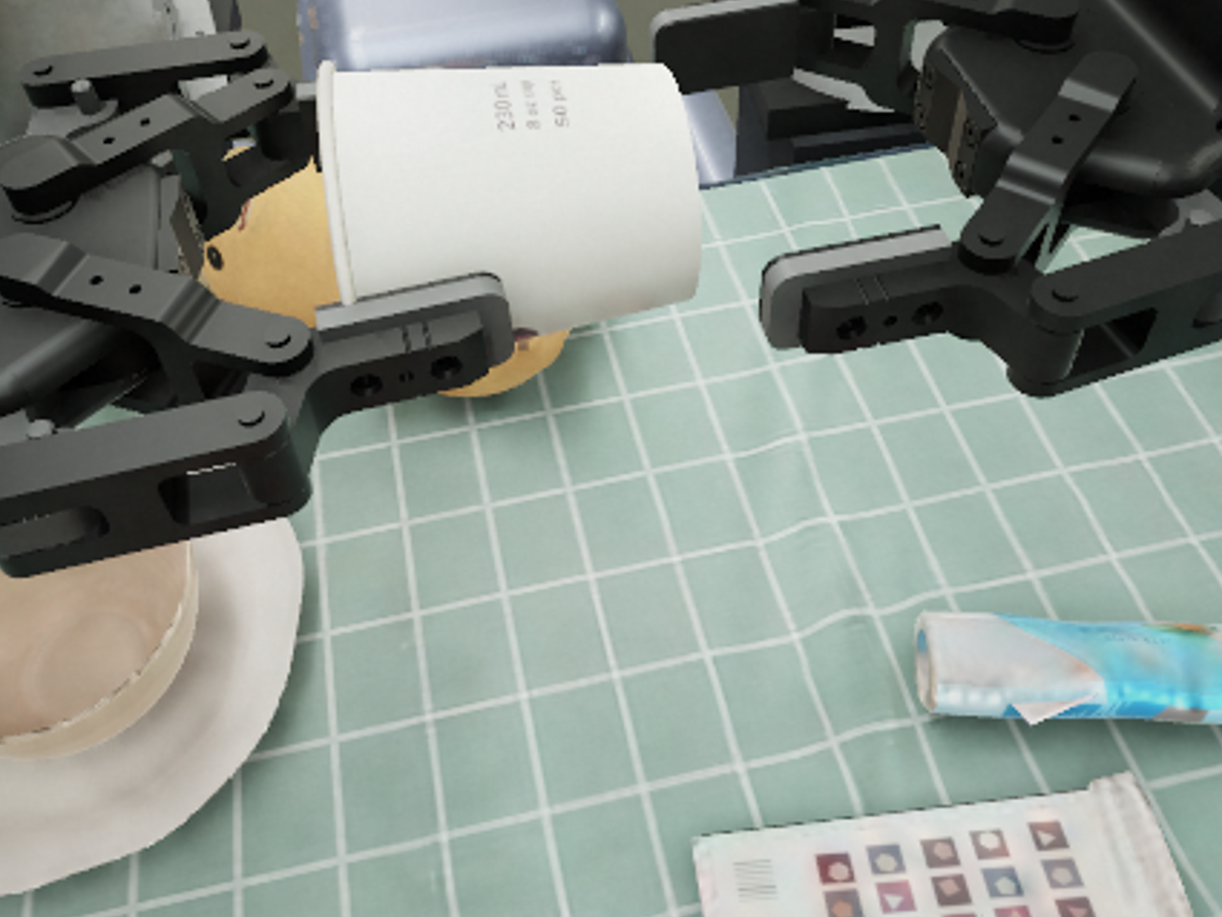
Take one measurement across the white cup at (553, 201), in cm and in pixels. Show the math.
Real size ≈ 7.6 cm
Opposite edges: (325, 200), (698, 203)
Apparent size = √((698 − 325)² + (203 − 200)²) = 373 px
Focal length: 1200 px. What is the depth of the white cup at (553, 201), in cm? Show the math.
Depth = focal length × real size ÷ apparent size = 1200 × 7.6 ÷ 373 = 24.5 cm
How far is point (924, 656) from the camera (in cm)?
49.2
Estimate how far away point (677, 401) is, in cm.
59.9
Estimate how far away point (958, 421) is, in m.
0.58
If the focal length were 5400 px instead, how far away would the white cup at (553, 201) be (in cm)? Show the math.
Depth = focal length × real size ÷ apparent size = 5400 × 7.6 ÷ 373 = 110.0 cm
